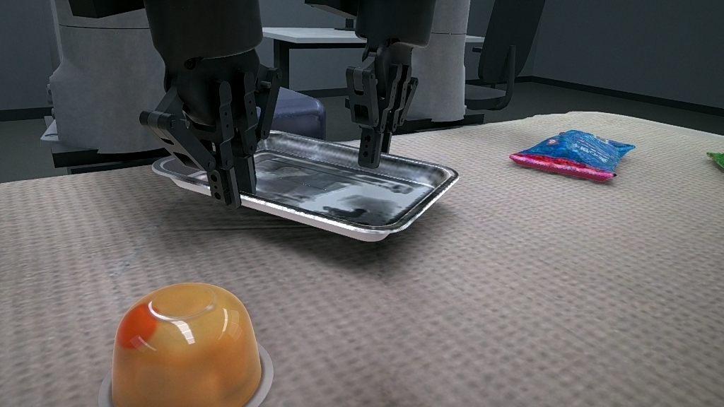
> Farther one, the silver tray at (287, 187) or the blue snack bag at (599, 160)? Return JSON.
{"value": "blue snack bag"}
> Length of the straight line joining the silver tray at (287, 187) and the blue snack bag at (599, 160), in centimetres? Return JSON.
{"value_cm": 41.3}
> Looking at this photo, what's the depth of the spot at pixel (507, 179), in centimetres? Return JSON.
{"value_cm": 62.3}
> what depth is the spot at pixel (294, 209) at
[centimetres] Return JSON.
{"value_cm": 39.5}
